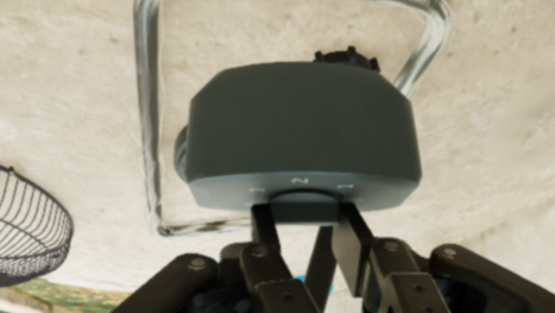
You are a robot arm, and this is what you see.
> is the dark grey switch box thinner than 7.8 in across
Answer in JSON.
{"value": true}
